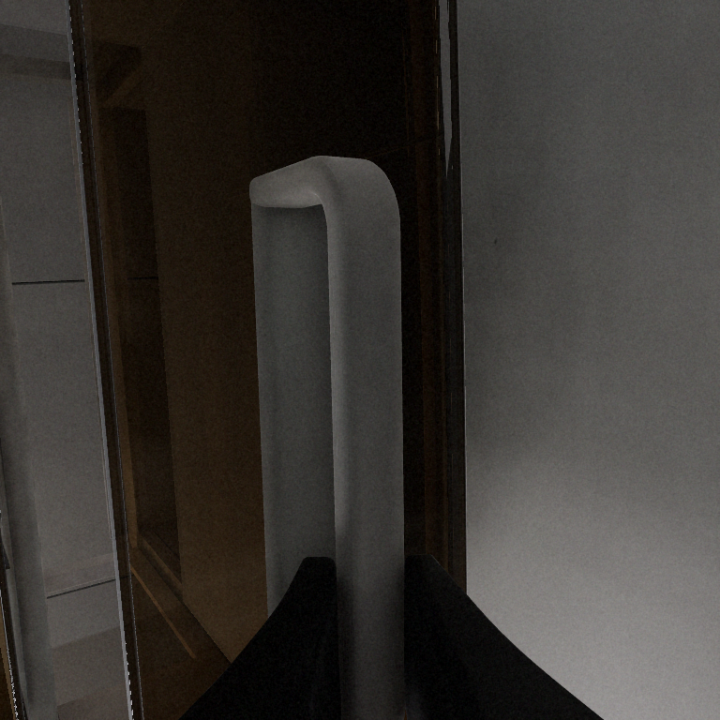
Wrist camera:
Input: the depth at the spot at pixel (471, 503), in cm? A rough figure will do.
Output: 31
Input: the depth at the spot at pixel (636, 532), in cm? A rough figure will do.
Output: 24
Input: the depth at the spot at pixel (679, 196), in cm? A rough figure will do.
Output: 21
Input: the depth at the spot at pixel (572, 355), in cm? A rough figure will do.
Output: 25
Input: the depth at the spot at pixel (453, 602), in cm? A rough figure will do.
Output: 9
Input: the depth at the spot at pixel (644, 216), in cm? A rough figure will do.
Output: 22
